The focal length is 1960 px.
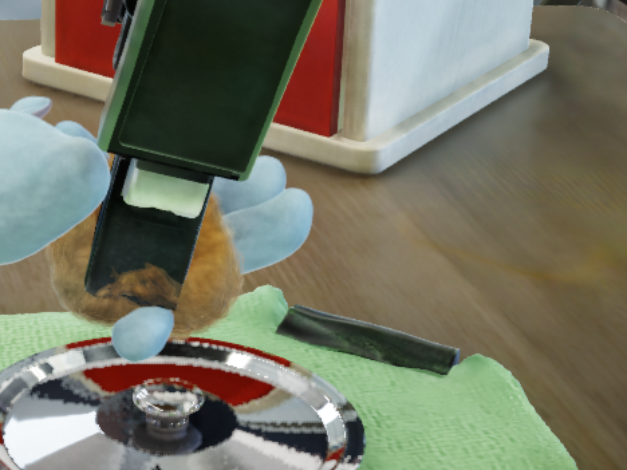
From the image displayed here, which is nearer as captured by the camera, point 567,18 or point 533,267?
point 533,267

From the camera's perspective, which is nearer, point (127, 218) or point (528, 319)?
point (127, 218)

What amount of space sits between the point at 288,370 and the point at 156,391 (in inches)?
1.89

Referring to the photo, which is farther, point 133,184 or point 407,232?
point 407,232

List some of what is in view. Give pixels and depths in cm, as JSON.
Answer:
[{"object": "silver pot lid", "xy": [227, 406], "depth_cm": 48.8}]

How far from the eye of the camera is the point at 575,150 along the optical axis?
694mm

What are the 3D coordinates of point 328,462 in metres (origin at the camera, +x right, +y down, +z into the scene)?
(0.004, 0.055, 0.473)

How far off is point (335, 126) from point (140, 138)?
272 millimetres

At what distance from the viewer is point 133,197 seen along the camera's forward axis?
41.3 centimetres

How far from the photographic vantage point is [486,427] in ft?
1.642

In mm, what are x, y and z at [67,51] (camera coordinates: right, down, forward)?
(-88, -66, 702)

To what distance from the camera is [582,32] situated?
0.819m

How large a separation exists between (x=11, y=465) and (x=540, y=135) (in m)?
0.303

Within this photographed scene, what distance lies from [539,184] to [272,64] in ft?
0.983

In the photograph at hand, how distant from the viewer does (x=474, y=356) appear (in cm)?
52.7

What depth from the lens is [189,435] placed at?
47.3 cm

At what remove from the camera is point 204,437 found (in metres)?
0.473

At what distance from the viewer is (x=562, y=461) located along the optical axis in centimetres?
48.7
